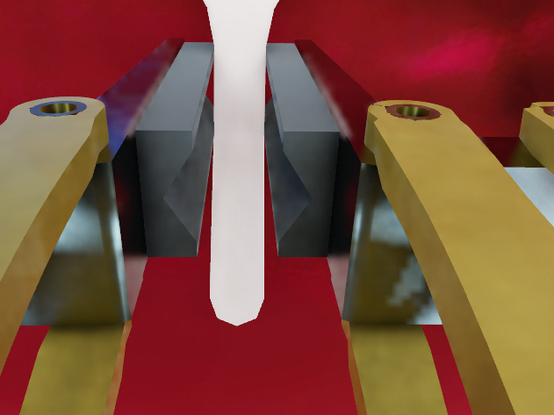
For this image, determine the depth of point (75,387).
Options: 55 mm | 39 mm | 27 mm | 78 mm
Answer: 55 mm
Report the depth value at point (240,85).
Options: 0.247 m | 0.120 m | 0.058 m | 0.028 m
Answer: 0.120 m
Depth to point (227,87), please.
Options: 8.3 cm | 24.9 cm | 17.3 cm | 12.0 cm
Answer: 12.0 cm
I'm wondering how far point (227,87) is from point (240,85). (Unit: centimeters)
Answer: 0.3 cm
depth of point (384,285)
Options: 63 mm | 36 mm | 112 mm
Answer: 63 mm
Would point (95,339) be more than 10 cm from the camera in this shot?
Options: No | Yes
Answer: No
